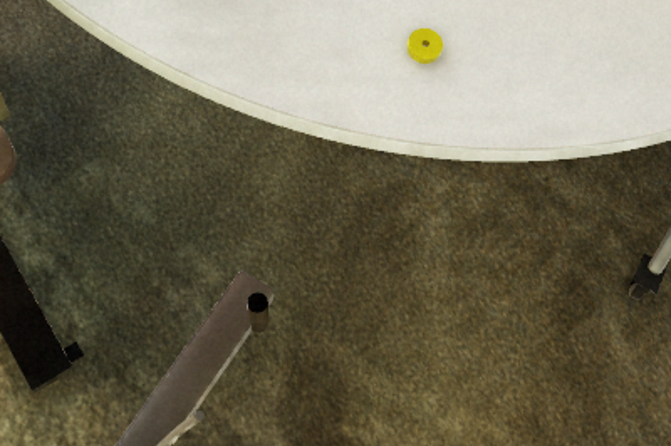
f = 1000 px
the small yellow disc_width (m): 0.037
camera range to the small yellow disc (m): 1.013
